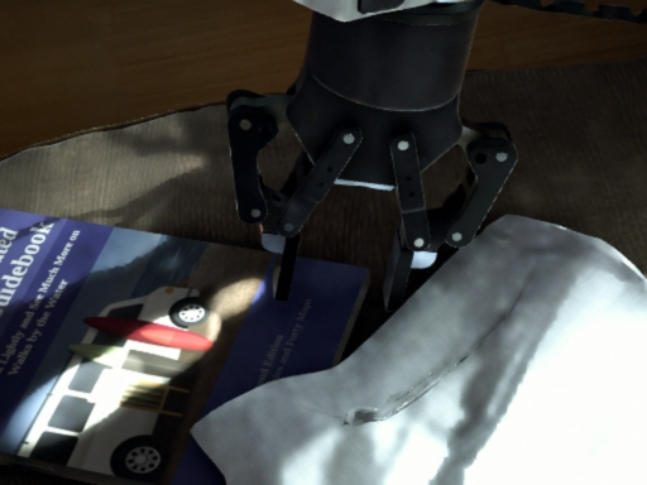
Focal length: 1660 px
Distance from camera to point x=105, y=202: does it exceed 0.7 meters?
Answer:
yep
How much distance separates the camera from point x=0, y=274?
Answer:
Depth: 0.877 meters.
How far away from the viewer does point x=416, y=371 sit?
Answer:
Maybe 0.794 meters.
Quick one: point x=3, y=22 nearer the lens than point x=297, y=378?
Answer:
nope
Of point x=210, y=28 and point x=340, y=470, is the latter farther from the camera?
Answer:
nope
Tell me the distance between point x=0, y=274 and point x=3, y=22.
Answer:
The distance is about 1.037 meters.
